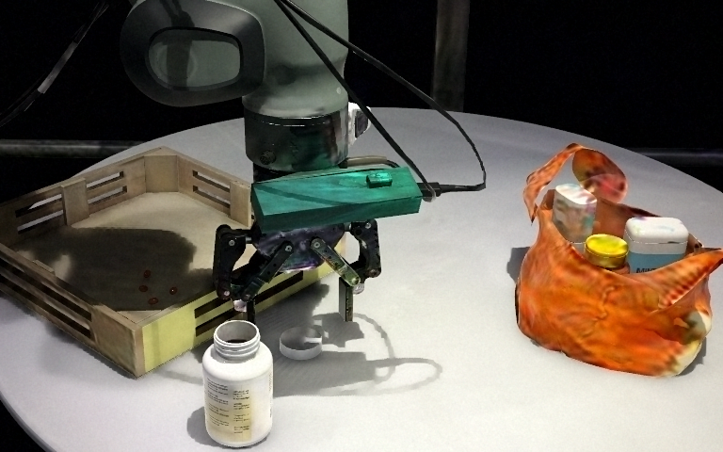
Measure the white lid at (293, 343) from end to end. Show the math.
Real size ~ 3.9 cm
Edges: (279, 343), (321, 343)
Apparent size = 321 - 279 = 42 px
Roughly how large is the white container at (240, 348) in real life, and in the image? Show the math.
Real size ~ 10.3 cm
Edges: (237, 320), (237, 447)
Apparent size = 447 - 320 = 127 px
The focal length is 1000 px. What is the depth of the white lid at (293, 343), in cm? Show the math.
Distance from the camera = focal length * real size / apparent size = 1000 * 3.9 / 42 = 92.9 cm
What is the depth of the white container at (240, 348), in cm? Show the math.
Distance from the camera = focal length * real size / apparent size = 1000 * 10.3 / 127 = 81.1 cm
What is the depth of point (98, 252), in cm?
108.0
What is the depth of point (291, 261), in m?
0.88
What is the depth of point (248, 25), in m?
0.75
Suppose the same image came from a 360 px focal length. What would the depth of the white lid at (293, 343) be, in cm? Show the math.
Distance from the camera = focal length * real size / apparent size = 360 * 3.9 / 42 = 33.4 cm
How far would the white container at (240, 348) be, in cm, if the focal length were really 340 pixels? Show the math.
Distance from the camera = focal length * real size / apparent size = 340 * 10.3 / 127 = 27.6 cm
